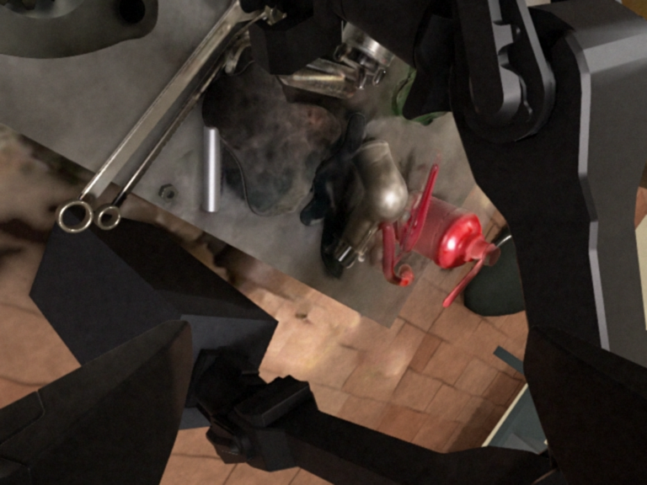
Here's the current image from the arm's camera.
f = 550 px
the dark crumpled rag located at (251, 119) further from lens than the red canister located at (444, 226)
(Y/N)
=> N
How far does the camera sit from the silver elbow pipe located at (371, 215)? Reply in plain English.
=> That's 0.612 meters.
Is the spot at pixel (324, 114) or is the spot at pixel (50, 197) the farther one from the camera? Reply in plain English.
=> Looks like the spot at pixel (50, 197).
I need to know which of the spot at pixel (253, 413) and the spot at pixel (70, 217) is farther from the camera. Reply in plain English.
=> The spot at pixel (70, 217), by depth.
What's the range from the camera to the small silver spanner located at (189, 104)? Reply in plain English.
=> 0.457 meters or so.
In this picture, how far from the camera is the spot at pixel (52, 23)? Reply in plain English.
=> About 0.200 meters.
Roughly how far is the spot at pixel (52, 23) from the dark crumpled rag located at (251, 119) in the actual scene? Reply in plain English.
=> Estimated: 0.289 meters.
In the actual world, the small silver spanner located at (189, 104) is how far from the red canister located at (444, 226)? Reply in plain English.
=> ~0.349 meters
